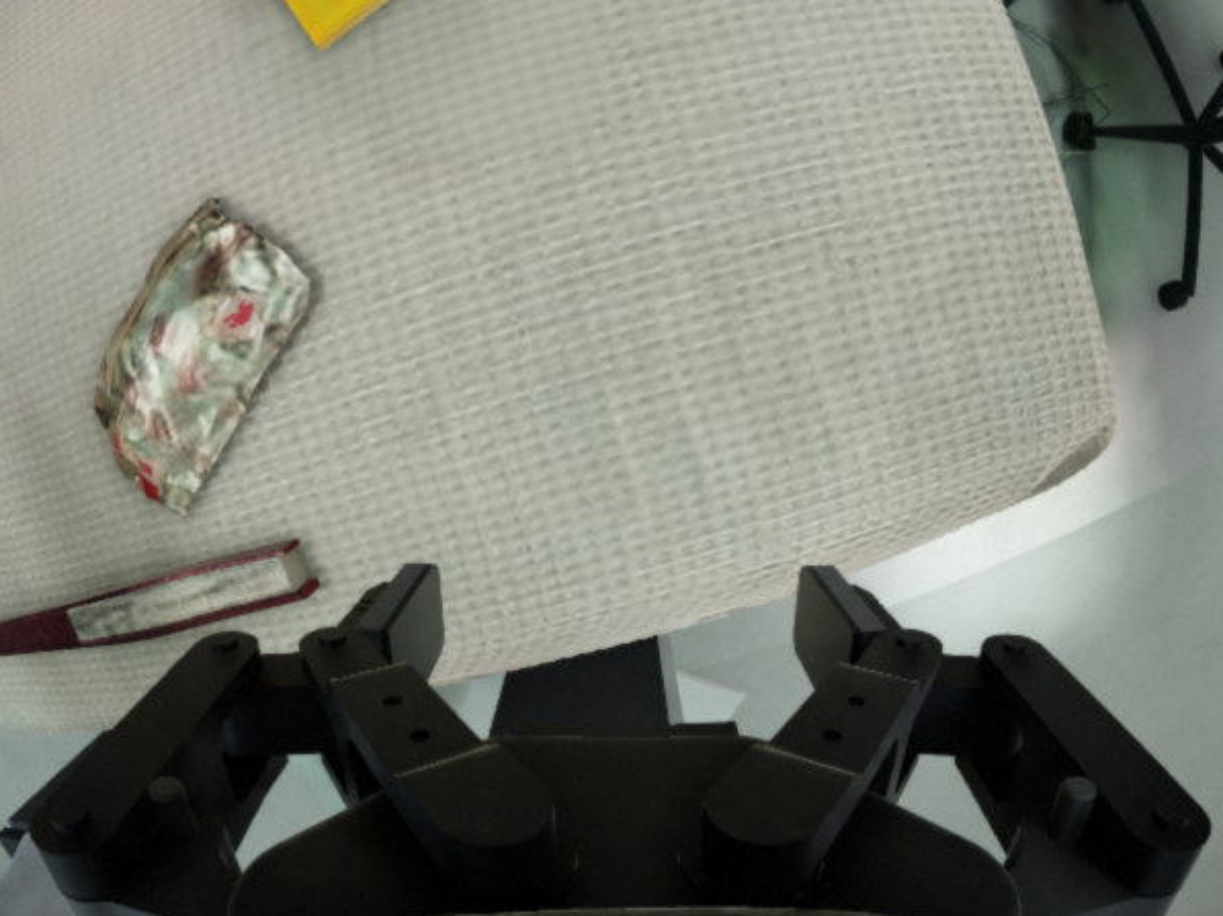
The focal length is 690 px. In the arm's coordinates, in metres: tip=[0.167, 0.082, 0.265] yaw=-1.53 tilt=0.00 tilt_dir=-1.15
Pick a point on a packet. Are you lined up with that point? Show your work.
Packet: at (179, 353)
Where the gripper would land: (615, 446)
Offset right in the image ≈ -0.221 m
Offset up in the image ≈ 0.049 m
Image right, in the arm's axes = (cos(yaw), sin(yaw)) = (cos(-1.53), sin(-1.53)) = (0.041, -0.999)
Image up, in the arm's axes = (-sin(yaw), cos(yaw)) = (0.999, 0.041)
Move = offset right · image right + offset up · image up = -0.221 · (0.041, -0.999) + 0.049 · (0.999, 0.041) = (0.040, 0.223) m
Target = tip + move = (0.167, 0.082) + (0.040, 0.223) = (0.207, 0.305) m
Length of the move = √(0.040² + 0.223²) = 0.227 m
Lined up (within 0.02 m)? 0.227 ≥ 0.02, so no
